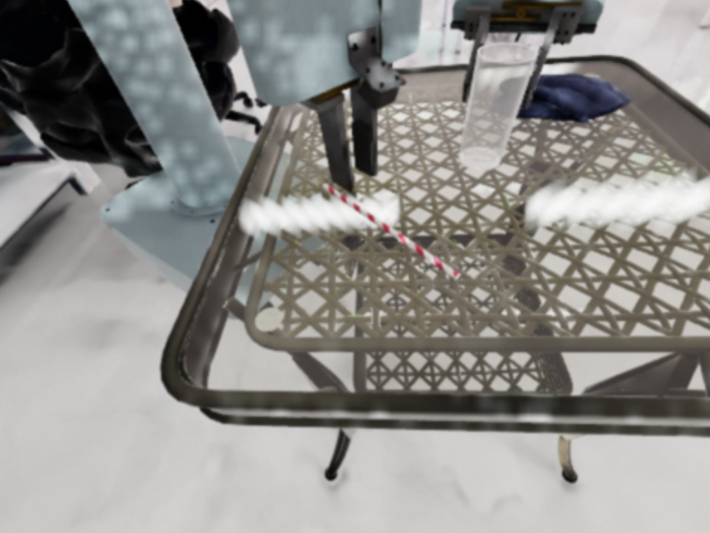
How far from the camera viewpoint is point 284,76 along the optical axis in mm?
222

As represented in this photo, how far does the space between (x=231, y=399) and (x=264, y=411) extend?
0.132ft

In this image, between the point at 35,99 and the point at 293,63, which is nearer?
the point at 293,63

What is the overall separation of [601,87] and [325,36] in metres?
0.451

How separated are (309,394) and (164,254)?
701 millimetres

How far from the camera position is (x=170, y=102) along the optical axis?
0.690 m

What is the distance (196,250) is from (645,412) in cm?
82.1

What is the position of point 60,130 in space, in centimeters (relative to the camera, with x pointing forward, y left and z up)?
(105.5, 95.0, 43.3)

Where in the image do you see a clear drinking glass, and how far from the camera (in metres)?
[495, 108], 0.352 metres

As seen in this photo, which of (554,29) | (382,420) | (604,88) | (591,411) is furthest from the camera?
(604,88)

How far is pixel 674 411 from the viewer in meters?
0.214

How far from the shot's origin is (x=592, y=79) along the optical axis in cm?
49.1

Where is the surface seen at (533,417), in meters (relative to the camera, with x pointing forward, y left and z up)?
(0.251, -0.139, -0.119)

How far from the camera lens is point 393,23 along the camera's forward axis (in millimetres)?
255

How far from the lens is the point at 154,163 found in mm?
974

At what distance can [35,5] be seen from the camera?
1.062 m

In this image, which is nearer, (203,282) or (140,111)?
(203,282)

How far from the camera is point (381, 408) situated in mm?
229
